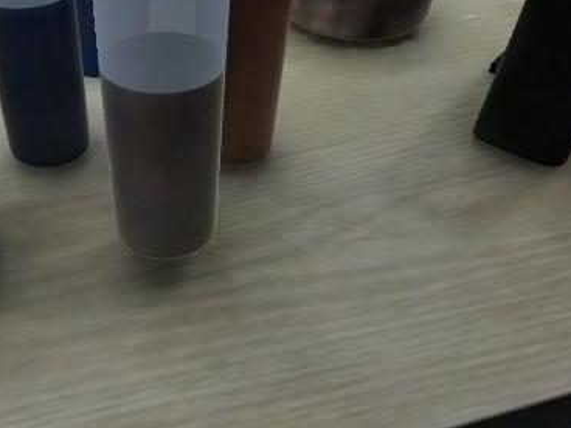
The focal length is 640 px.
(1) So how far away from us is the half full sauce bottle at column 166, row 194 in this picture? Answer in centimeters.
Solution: approx. 25.7 cm
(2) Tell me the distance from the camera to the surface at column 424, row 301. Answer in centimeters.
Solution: approx. 31.1 cm
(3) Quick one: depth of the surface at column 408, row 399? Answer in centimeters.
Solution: approx. 26.7 cm
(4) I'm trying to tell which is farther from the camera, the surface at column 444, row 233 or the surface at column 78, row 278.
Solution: the surface at column 444, row 233
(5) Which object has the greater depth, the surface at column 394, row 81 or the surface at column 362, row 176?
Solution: the surface at column 394, row 81
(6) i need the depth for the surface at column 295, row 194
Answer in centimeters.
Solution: approx. 36.3 cm
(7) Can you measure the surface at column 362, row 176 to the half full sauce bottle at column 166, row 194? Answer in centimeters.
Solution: approx. 15.5 cm
